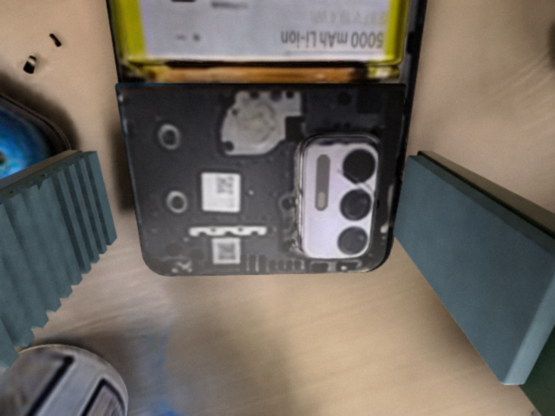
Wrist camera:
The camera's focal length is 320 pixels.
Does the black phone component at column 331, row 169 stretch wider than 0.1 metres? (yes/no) no
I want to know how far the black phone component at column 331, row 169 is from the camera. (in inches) 3.1
